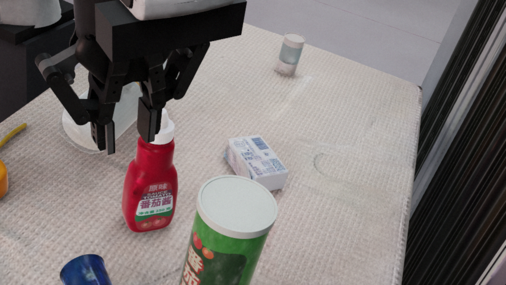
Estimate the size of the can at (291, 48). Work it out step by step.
True size: about 8.5 cm
Edge pixels: (284, 75), (296, 33)
Size in pixels = sqrt((296 - 284)^2 + (75 - 33)^2) = 44 px
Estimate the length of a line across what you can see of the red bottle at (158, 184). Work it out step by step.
True size: about 6.5 cm
Edge pixels: (123, 184), (178, 184)
Size in pixels = 178 - 123 = 55 px
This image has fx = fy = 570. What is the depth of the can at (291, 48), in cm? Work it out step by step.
Distance = focal length * true size / size in pixels = 570 * 8.5 / 44 = 110.1 cm
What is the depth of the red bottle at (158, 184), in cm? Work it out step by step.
Distance = focal length * true size / size in pixels = 570 * 6.5 / 55 = 67.4 cm
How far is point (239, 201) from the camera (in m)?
0.480
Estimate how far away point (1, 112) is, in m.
1.112
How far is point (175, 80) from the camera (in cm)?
47.9
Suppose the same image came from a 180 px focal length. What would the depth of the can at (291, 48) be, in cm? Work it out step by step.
Distance = focal length * true size / size in pixels = 180 * 8.5 / 44 = 34.8 cm
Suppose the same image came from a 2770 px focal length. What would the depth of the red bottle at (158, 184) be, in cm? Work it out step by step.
Distance = focal length * true size / size in pixels = 2770 * 6.5 / 55 = 327.4 cm
